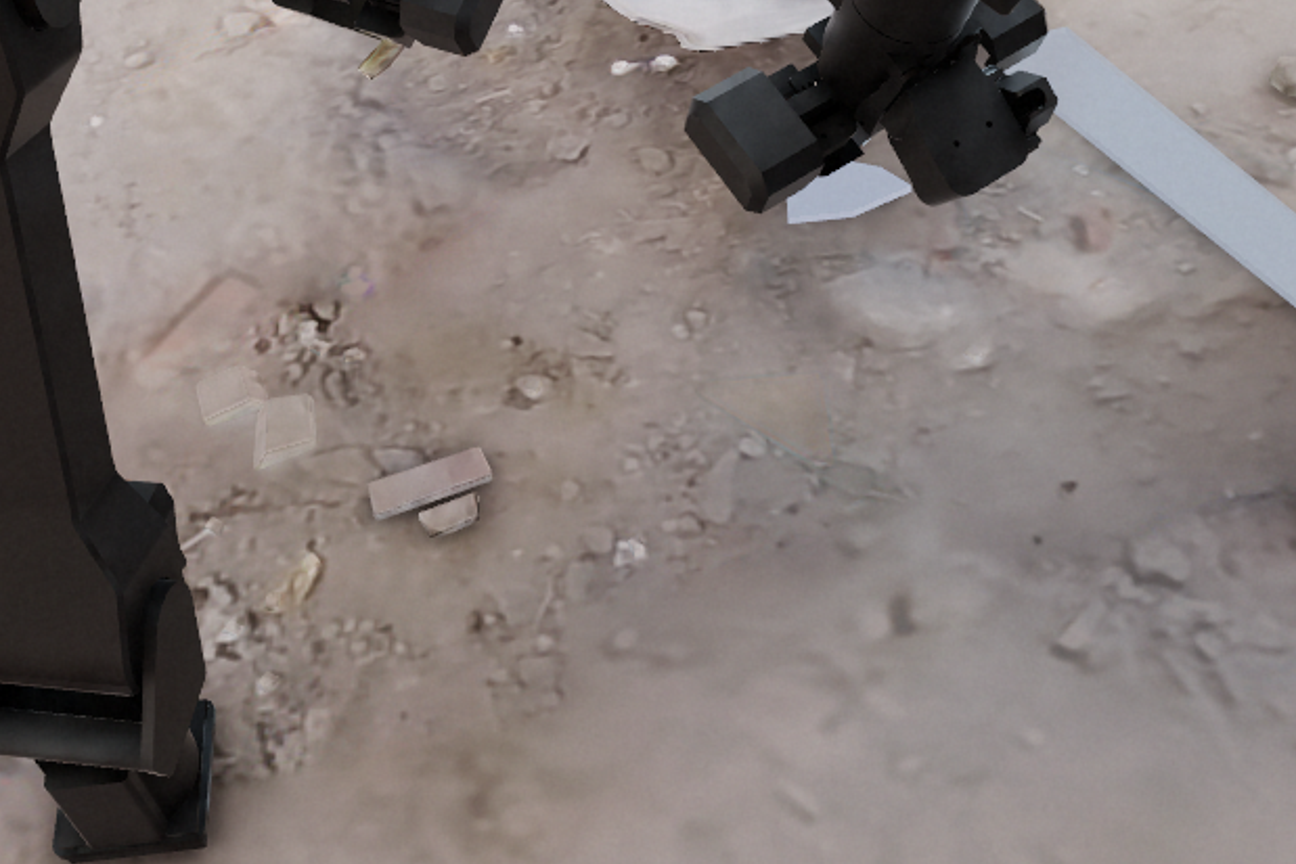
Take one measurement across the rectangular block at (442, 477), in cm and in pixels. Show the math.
Actual span ~ 6.0 cm
Edges: (370, 502), (487, 463)
Apparent span = sqrt((487 - 370)**2 + (502 - 463)**2) = 123 px
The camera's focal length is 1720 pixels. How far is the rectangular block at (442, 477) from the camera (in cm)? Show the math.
Depth = focal length * actual span / apparent span = 1720 * 6.0 / 123 = 83.9 cm
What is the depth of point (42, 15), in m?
0.545
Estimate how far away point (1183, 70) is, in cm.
98.4
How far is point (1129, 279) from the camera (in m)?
0.886
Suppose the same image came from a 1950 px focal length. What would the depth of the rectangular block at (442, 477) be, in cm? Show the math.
Depth = focal length * actual span / apparent span = 1950 * 6.0 / 123 = 95.1 cm
